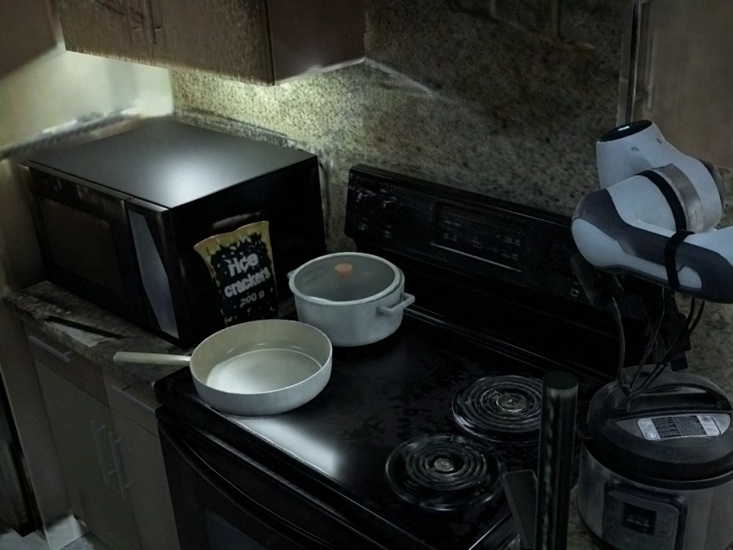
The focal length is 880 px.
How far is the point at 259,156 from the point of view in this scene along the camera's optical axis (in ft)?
7.01

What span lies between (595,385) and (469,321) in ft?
1.08

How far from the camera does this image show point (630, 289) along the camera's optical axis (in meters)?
1.21

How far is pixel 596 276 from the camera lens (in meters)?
1.15

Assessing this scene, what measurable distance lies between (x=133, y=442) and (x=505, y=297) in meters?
0.98

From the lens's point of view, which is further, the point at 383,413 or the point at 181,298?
the point at 181,298

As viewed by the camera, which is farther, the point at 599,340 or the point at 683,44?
the point at 599,340

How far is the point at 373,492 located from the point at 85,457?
4.109ft

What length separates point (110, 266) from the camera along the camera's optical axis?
2.06m

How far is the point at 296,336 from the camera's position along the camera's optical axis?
6.009 feet

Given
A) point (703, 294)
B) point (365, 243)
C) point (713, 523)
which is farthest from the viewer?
point (365, 243)

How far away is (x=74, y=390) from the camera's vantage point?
2.29m

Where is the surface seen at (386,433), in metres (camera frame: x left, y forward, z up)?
(-0.036, 1.578, -0.284)

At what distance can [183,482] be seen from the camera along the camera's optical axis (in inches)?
71.06

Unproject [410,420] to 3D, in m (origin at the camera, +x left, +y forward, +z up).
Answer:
(-0.081, 1.612, -0.265)

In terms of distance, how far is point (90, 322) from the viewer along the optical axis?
2.15m

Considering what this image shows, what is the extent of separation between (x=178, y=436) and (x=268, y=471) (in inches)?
9.28
